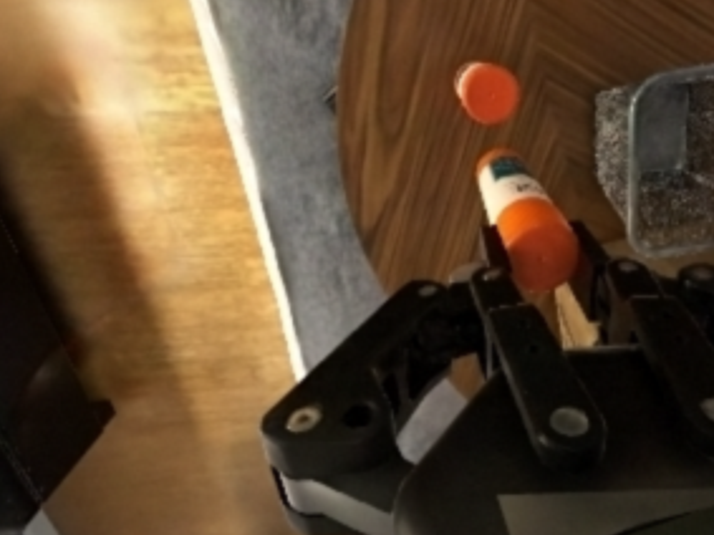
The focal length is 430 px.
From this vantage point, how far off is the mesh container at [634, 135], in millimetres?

184 mm

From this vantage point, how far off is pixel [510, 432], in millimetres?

74 mm

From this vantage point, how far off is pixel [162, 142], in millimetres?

1361 mm

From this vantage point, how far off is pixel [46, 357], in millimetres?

1588 mm

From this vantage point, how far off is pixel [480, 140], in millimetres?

303 mm

